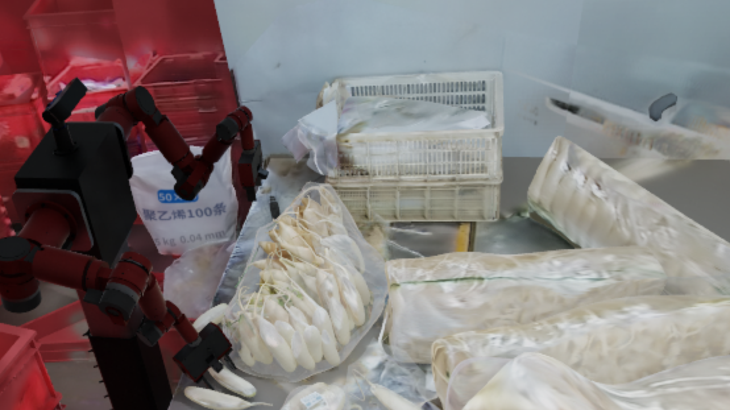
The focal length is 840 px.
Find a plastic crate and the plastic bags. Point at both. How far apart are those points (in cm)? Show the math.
Plastic crate: at (494, 150), depth ≈ 265.6 cm
Plastic bags: at (406, 110), depth ≈ 286.2 cm
Difference in the image plane ≈ 30.5 cm
Depth difference = 286.2 - 265.6 = 20.6 cm
Distance = sqrt(difference in the image plane^2 + depth difference^2) = sqrt(30.5^2 + 20.6^2) = 36.8 cm
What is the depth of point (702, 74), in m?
2.777
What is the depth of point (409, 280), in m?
2.320
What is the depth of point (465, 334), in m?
2.142
